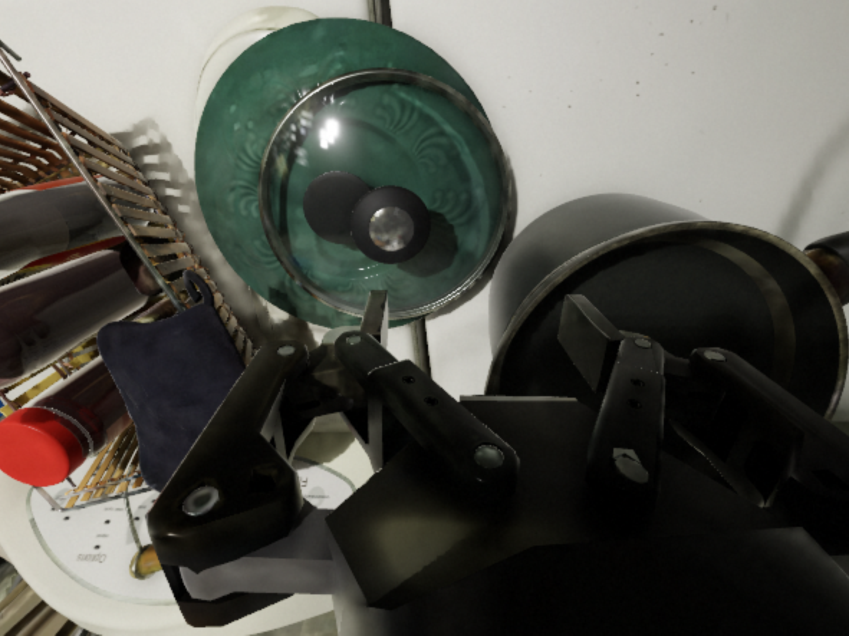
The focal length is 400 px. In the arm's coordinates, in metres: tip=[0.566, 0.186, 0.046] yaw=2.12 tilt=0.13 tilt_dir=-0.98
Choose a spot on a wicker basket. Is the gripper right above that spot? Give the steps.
Wicker basket: pixel (66, 145)
Where the gripper would land: (467, 222)
Error right in the image ≈ -0.245 m
Error up in the image ≈ 0.047 m
Image right, in the arm's axes = (cos(yaw), sin(yaw)) = (cos(2.12), sin(2.12)) = (-0.522, 0.853)
Image up, in the arm's axes = (-sin(yaw), cos(yaw)) = (-0.853, -0.522)
Move = error right × image right + error up × image up = -0.245 × (-0.522, 0.853) + 0.047 × (-0.853, -0.522) = (0.088, -0.234) m
Target = tip + move = (0.566, 0.186) + (0.088, -0.234) = (0.654, -0.048) m
Length of the move = √(0.088² + (-0.234)²) = 0.250 m
Lined up (within 0.02 m)? 0.250 ≥ 0.02, so no
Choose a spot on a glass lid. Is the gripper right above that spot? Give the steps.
Glass lid: pixel (378, 207)
Where the gripper would land: (467, 222)
Error right in the image ≈ -0.057 m
Error up in the image ≈ 0.017 m
Image right, in the arm's axes = (cos(yaw), sin(yaw)) = (cos(2.12), sin(2.12)) = (-0.522, 0.853)
Image up, in the arm's axes = (-sin(yaw), cos(yaw)) = (-0.853, -0.522)
Move = error right × image right + error up × image up = -0.057 × (-0.522, 0.853) + 0.017 × (-0.853, -0.522) = (0.015, -0.057) m
Target = tip + move = (0.566, 0.186) + (0.015, -0.057) = (0.581, 0.129) m
Length of the move = √(0.015² + (-0.057)²) = 0.059 m
Lined up (within 0.02 m)? 0.059 ≥ 0.02, so no
